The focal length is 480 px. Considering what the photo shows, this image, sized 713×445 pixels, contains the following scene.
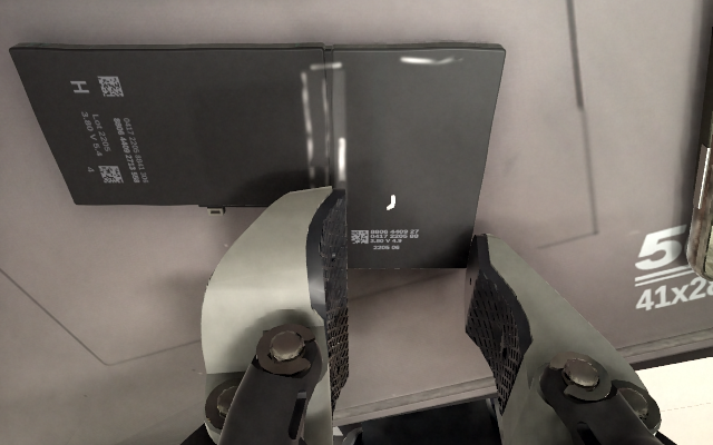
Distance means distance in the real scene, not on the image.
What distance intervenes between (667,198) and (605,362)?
0.057 metres

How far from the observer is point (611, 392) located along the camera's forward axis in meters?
0.073

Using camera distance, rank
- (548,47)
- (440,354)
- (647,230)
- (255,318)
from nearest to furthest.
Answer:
(255,318)
(548,47)
(647,230)
(440,354)

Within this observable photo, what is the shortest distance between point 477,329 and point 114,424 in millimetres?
146

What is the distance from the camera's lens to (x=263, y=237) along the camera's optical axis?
8.0 centimetres

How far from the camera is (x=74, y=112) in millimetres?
100

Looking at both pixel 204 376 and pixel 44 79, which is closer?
pixel 44 79

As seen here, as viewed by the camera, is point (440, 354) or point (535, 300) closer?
point (535, 300)

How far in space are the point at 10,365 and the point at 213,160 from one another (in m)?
0.115

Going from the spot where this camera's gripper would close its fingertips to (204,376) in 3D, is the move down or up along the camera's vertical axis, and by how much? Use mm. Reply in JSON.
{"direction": "down", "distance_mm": 46}

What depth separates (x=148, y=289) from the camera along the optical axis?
137 mm

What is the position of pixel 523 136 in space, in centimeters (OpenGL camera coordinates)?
(3.8, 2.0, -10.9)

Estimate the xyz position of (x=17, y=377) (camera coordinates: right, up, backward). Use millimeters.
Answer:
(-115, -52, -162)

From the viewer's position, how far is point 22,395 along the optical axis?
168mm

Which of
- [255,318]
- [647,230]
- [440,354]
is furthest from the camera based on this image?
[440,354]

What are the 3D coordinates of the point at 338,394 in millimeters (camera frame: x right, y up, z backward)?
(-5, -44, -122)

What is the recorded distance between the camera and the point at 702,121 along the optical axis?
0.341 feet

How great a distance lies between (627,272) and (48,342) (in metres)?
0.175

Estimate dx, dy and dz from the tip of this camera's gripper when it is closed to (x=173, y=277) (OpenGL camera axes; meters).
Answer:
(-0.064, -0.009, -0.009)

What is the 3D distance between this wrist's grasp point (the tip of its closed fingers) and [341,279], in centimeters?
2.9

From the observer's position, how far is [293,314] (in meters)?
0.077

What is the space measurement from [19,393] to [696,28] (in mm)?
221

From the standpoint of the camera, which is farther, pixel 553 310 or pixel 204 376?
pixel 204 376

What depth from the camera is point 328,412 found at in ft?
0.255

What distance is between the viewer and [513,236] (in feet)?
0.414

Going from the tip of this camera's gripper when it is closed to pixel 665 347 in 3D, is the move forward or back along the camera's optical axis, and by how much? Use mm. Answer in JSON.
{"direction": "forward", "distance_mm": 23}
